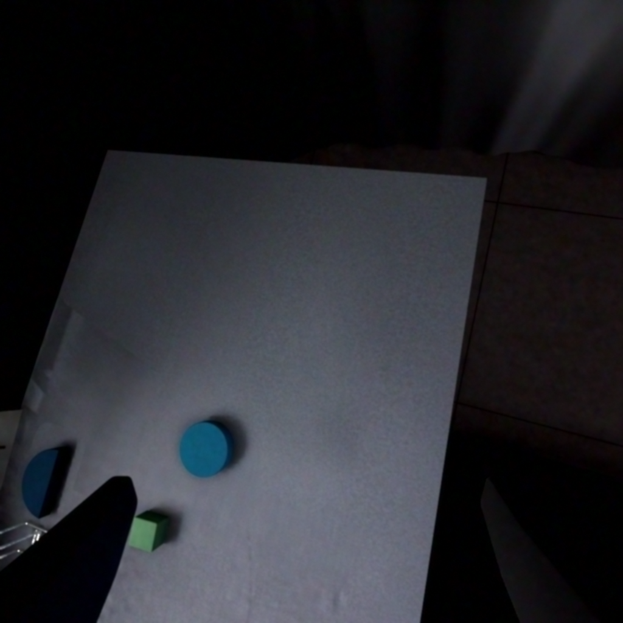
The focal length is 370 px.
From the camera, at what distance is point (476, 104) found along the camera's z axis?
37.82 inches

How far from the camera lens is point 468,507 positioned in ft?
2.811

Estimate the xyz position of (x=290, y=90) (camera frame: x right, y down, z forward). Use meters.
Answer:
(-0.056, -0.590, 0.989)

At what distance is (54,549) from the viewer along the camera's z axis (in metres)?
0.069

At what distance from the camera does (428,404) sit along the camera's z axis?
13.58 inches

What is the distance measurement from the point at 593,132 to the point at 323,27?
72.7 cm

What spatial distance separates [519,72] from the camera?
32.16 inches

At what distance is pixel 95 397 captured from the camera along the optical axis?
1.386ft

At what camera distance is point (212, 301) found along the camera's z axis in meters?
0.411

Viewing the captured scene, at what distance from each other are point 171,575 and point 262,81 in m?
1.015

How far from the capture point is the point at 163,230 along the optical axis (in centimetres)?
44.0

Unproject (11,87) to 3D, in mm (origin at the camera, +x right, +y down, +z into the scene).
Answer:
(-518, -386, 637)

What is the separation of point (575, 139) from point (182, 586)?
4.181ft

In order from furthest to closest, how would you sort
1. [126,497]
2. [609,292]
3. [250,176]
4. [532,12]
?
1. [609,292]
2. [532,12]
3. [250,176]
4. [126,497]

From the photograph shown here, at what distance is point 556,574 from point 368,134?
4.054ft

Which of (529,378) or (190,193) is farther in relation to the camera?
(529,378)

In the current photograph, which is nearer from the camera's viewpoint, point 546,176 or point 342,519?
point 342,519
